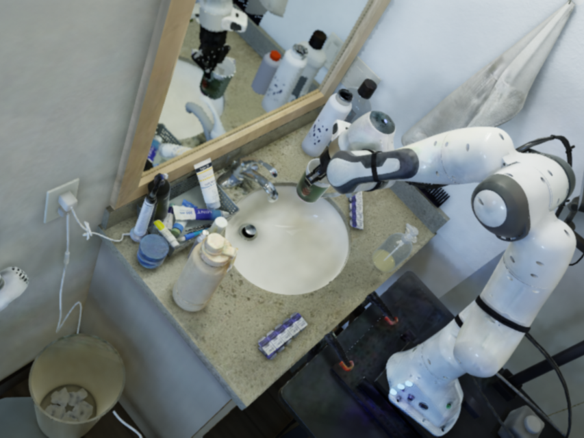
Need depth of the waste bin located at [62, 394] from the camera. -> 1.90 meters
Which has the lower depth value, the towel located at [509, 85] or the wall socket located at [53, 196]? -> the wall socket
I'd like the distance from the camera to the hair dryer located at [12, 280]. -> 1.22 meters
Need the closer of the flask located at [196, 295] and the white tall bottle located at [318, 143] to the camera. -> the flask
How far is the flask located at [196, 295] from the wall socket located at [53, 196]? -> 0.38 meters
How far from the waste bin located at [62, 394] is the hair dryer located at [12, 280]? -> 0.83 meters
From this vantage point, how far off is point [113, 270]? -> 1.54 meters
